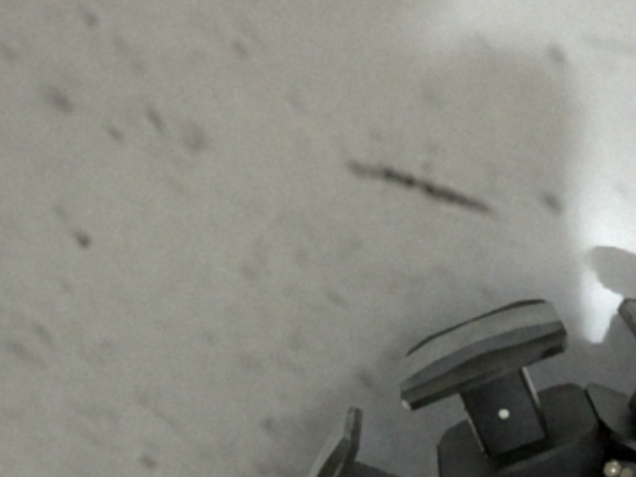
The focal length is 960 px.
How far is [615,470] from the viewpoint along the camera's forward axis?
0.119 meters

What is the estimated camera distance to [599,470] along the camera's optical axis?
0.405ft

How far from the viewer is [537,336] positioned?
12.1cm

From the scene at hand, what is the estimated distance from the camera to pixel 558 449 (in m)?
0.119

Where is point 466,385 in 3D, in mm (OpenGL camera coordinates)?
(18, -18, -117)

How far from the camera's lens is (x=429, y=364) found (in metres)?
0.123

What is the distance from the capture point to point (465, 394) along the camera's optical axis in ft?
0.403

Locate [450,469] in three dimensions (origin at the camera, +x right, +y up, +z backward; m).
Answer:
(0.018, -0.031, -0.126)

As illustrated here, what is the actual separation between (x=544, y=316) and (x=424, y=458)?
32mm

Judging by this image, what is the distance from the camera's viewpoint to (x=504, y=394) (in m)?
0.122

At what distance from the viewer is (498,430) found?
124mm

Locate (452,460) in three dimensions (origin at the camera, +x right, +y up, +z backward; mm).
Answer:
(18, -30, -129)

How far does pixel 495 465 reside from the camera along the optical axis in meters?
0.122
